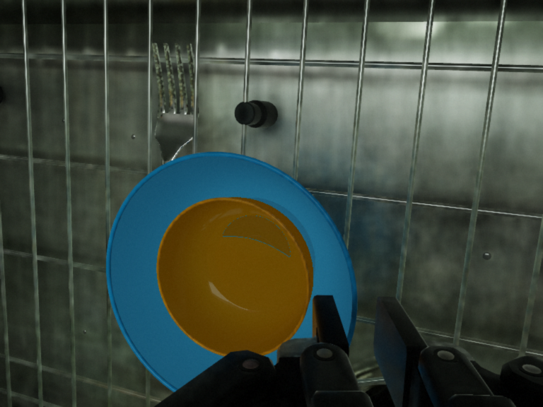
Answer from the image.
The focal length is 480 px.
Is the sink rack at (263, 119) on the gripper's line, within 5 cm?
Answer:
No
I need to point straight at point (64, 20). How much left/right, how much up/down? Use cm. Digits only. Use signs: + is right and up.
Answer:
(-14.0, 11.8)
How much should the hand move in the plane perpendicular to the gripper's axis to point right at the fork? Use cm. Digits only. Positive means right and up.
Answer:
(-8.1, 6.4)
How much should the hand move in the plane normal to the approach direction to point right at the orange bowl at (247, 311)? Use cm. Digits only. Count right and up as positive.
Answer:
(-4.1, -3.0)
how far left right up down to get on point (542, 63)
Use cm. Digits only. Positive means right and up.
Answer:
(9.2, 9.2)
